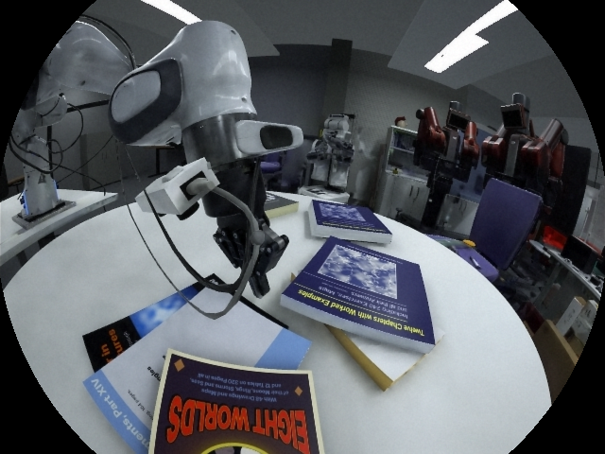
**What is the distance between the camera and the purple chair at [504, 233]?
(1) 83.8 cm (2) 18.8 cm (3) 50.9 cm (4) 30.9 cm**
(1)

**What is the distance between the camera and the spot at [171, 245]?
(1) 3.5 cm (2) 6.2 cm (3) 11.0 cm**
(3)

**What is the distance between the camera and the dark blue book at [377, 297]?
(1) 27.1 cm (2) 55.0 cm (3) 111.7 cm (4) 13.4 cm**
(1)

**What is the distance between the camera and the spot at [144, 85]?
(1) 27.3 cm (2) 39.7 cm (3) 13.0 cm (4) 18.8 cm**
(3)

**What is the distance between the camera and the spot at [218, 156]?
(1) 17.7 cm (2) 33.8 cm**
(1)

